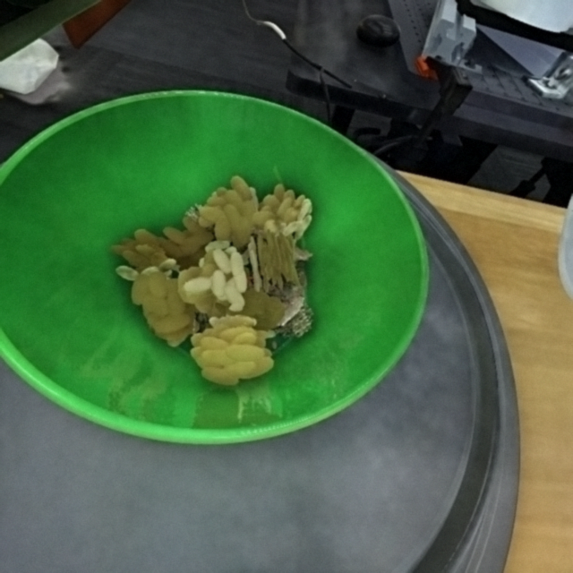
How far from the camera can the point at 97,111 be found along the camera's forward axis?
12.0 centimetres

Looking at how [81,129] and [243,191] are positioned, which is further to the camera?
[243,191]

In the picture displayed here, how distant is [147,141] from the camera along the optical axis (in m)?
0.14

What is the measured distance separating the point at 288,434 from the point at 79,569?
8.7 centimetres

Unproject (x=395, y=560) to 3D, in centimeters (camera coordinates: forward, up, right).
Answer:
(11.7, -11.4, 4.5)

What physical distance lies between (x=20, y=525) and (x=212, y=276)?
11.4cm

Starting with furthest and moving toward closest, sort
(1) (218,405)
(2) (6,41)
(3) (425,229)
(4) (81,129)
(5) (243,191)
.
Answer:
1. (3) (425,229)
2. (5) (243,191)
3. (4) (81,129)
4. (1) (218,405)
5. (2) (6,41)

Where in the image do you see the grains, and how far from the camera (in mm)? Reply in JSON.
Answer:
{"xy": [241, 349], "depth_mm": 107}

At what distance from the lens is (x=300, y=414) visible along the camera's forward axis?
0.247ft

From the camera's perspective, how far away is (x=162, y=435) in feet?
0.21

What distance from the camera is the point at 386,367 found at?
3.33 inches

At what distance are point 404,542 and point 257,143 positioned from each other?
0.674 feet

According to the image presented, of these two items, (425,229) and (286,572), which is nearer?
(286,572)

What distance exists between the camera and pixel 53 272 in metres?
0.11

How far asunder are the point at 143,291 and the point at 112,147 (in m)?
0.07

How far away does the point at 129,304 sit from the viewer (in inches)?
5.35

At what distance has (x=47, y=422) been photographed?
119mm

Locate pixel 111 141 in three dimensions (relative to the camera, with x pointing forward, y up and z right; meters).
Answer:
(0.129, 0.066, -0.080)
